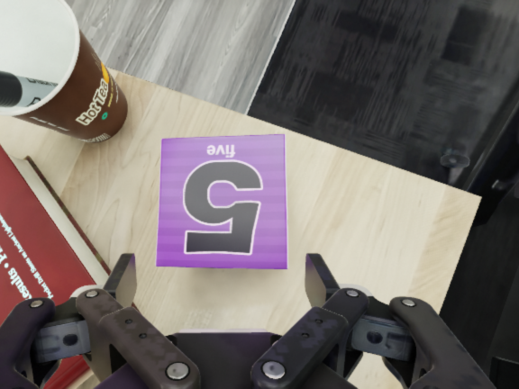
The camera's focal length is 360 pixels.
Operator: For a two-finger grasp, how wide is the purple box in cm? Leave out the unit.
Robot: 7.9
